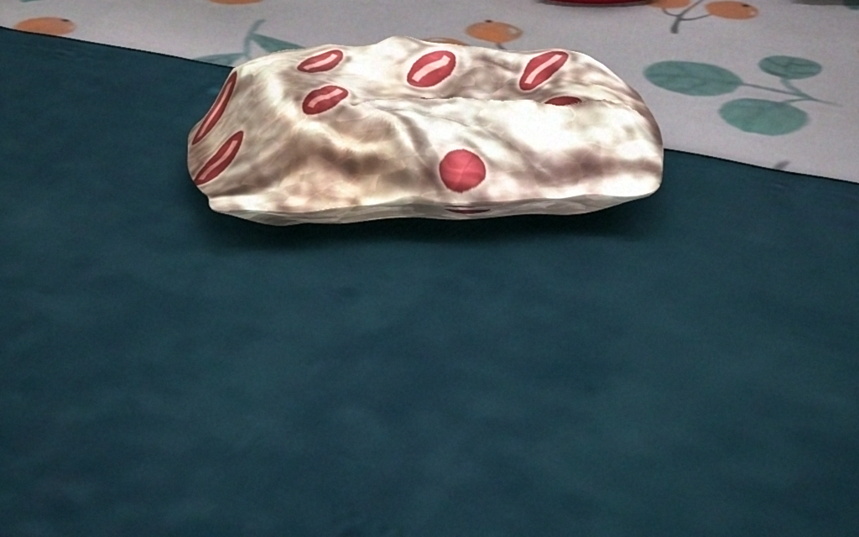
Physically, the shiny cream snack packet at (542, 108) is about 6.1 in in length.
The distance from the camera to the shiny cream snack packet at (542, 108) is 31.1 in.
